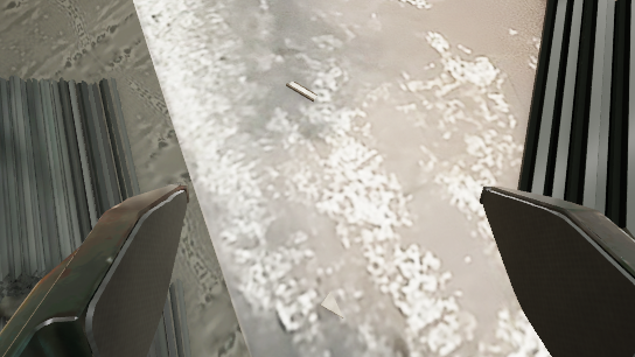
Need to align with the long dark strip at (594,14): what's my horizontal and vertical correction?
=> Right: 239 mm; up: 14 mm.
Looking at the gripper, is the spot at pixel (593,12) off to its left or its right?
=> Right.
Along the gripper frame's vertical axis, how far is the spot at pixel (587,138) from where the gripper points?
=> Down: 55 mm.
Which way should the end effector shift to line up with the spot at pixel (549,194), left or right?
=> Right.
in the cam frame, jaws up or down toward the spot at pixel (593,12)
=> Up.
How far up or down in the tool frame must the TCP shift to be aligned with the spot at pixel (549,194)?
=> Down: 87 mm.
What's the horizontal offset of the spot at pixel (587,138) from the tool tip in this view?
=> Right: 191 mm.
